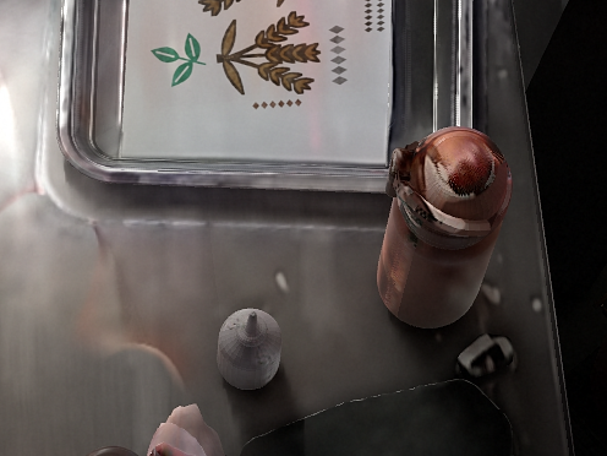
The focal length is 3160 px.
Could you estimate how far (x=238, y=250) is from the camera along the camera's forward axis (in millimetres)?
1945

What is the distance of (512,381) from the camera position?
192.7cm

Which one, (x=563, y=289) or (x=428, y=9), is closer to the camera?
(x=428, y=9)

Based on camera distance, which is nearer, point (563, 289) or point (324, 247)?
point (324, 247)

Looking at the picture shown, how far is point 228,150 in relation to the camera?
6.434ft

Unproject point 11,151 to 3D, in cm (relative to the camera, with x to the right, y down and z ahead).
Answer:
(-18.1, -4.7, 195.7)

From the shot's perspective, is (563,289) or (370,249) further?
(563,289)

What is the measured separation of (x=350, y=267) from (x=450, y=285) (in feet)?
0.392

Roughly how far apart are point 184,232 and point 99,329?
0.080m

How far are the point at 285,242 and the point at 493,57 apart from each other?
180mm

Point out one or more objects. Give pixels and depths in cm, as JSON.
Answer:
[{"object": "squeeze bottle", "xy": [239, 354], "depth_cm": 186.2}, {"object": "steel tray", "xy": [86, 97], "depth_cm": 196.3}]

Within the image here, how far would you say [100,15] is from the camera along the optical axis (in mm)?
1986

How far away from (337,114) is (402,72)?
0.050 m

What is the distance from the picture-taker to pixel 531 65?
2.204 metres

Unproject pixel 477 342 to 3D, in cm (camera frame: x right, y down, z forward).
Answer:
(10.6, 7.0, 192.7)

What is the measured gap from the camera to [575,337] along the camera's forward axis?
271.5cm

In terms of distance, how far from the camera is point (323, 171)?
1950mm

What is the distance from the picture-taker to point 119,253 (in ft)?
6.366
